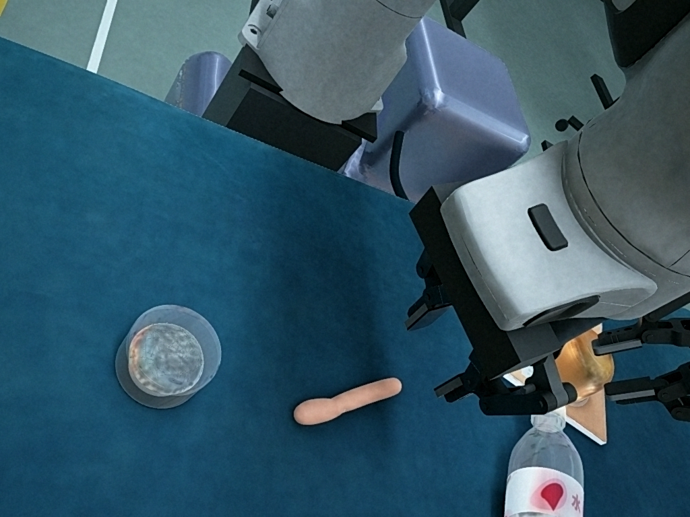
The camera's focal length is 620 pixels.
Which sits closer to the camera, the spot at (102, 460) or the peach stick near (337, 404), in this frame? Pretty sure it's the spot at (102, 460).
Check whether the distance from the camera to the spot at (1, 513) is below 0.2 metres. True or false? false
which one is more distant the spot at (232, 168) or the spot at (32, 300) The spot at (232, 168), by depth.
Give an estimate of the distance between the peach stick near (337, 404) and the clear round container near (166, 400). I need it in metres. Straight line: 0.134 metres.
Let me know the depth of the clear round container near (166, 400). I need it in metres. Estimated at 0.393 metres.
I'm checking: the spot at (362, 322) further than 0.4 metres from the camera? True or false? true
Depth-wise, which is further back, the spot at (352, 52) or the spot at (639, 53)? The spot at (352, 52) sits farther back.
